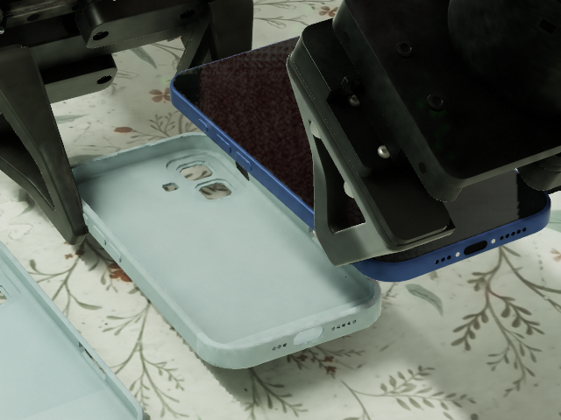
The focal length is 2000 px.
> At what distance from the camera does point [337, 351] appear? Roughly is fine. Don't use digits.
seventy-seven centimetres
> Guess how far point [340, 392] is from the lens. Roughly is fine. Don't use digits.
seventy-five centimetres
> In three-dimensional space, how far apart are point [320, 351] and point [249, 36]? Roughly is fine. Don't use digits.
fifteen centimetres
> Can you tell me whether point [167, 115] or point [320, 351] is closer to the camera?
point [320, 351]
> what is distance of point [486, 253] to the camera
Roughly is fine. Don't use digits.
eighty-two centimetres
